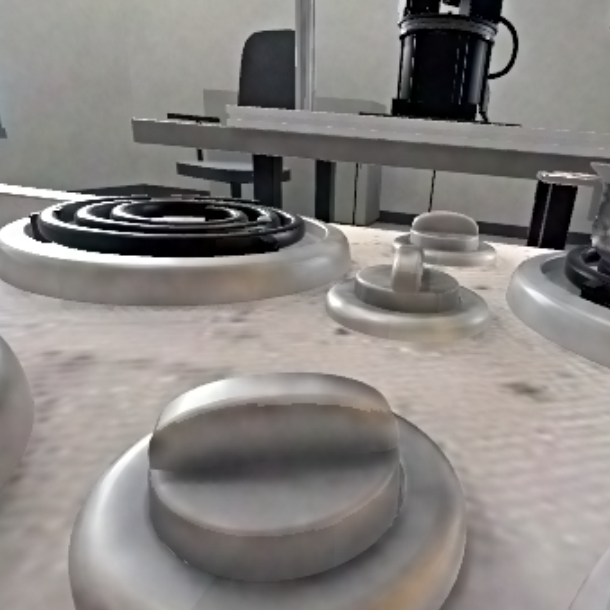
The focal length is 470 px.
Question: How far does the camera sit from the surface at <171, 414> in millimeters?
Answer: 64 millimeters

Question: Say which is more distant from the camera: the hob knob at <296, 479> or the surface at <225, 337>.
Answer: the surface at <225, 337>

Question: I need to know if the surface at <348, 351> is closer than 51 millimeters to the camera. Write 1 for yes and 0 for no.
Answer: 0

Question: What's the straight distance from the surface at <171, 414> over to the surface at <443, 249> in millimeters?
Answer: 183 millimeters

